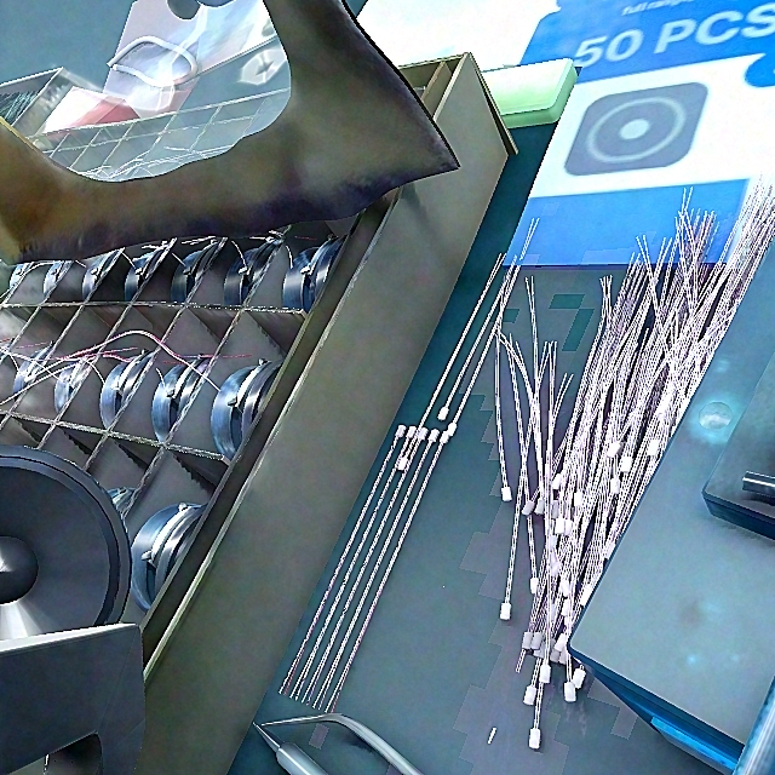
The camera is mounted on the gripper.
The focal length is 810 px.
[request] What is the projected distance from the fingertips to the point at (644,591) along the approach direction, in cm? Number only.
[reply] 9.5
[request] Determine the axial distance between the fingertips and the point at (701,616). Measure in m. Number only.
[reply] 0.085
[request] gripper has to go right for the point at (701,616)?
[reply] yes
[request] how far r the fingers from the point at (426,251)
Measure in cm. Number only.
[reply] 29.9
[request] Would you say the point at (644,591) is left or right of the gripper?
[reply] right
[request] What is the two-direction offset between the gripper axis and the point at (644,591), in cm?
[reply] right by 5.4, down by 2.9
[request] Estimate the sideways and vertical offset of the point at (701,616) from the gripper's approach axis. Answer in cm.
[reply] right by 6.4, down by 3.1
